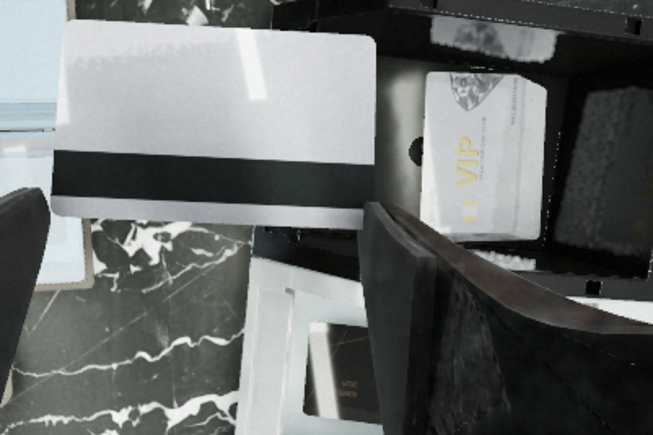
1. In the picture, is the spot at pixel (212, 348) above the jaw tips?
No.
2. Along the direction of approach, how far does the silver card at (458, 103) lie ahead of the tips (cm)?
Approximately 13 cm.
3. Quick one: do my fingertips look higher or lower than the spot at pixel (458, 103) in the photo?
Lower.
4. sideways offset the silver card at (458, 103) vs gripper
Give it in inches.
Right: 5 in.
